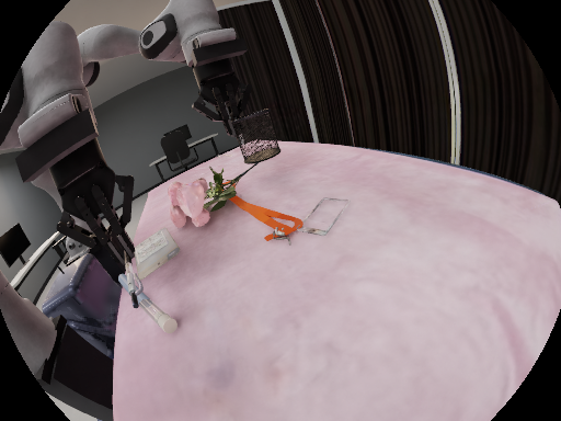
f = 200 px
How much extra distance from the camera does the blue-grey tube at (152,311) have compared with the spot at (472,303), in cm? 8.2 cm.
Tell me how far into the scene the pink flower bouquet at (185,202) sits, measured from the camera. Use cm. 35.6 cm.
At what distance from the camera does the spot at (298,365) appear, in cm? 13.6 cm.
i need the depth for the black mesh pen holder at (277,151)
Use cm. 42.1 cm.
What is the Euclidean distance between the clear badge holder at (324,218) and the orange lanyard at (285,229), in cm? 6.3 cm.
Is it more than 50 cm from the camera to the orange lanyard at (285,229)? (Y/N) N.
